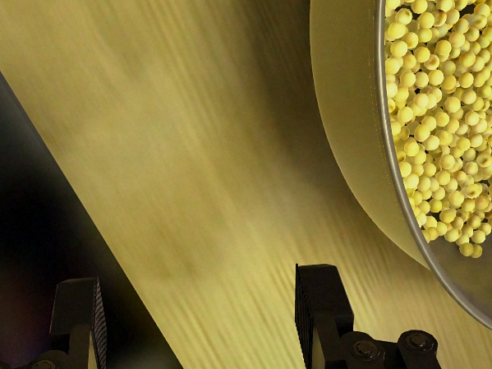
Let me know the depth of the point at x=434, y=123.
Somewhere near 37.5 centimetres.

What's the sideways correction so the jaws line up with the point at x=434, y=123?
It comes to 11.9 centimetres to the right.

